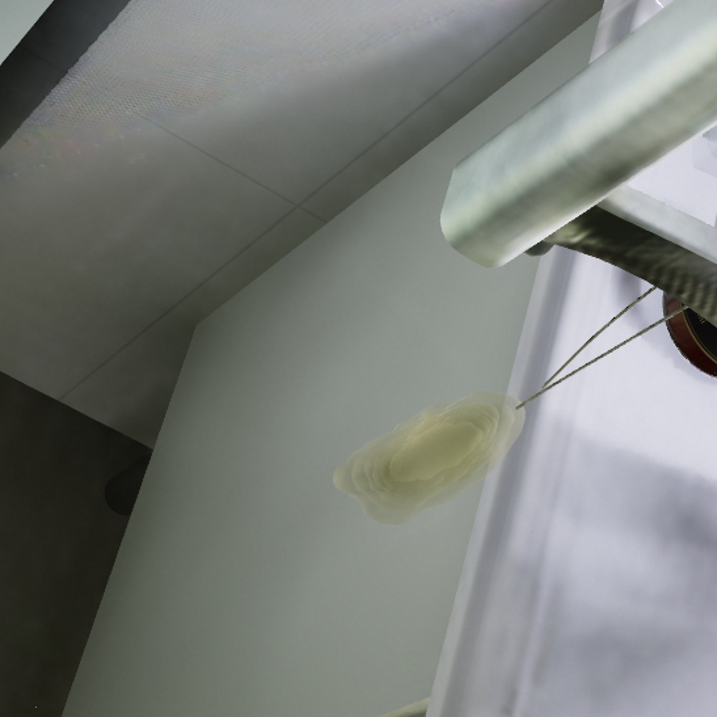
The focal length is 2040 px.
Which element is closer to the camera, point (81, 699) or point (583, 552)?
point (583, 552)

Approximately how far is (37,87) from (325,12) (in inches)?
9.37

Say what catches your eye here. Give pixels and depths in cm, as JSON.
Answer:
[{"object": "pale yellow bath sponge", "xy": [469, 446], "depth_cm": 65.2}]

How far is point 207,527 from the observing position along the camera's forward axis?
1321 millimetres

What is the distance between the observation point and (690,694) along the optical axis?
0.96m

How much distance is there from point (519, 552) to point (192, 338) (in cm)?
67.8

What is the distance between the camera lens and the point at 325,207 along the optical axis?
139.1cm

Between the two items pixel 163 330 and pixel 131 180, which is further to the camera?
pixel 163 330

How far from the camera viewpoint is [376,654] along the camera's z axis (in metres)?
1.01

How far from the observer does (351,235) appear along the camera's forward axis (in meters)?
1.35

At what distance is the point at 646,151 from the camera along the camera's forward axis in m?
0.50

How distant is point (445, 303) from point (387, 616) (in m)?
0.21

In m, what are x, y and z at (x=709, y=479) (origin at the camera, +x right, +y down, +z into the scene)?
(0.175, 0.060, 1.014)

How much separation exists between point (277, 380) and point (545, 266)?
35.2 cm

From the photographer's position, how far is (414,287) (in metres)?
1.21

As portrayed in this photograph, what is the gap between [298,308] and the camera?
137.3 centimetres

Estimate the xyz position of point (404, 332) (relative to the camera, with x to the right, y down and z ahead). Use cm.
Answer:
(2.7, -1.5, 118.6)

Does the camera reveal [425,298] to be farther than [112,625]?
No
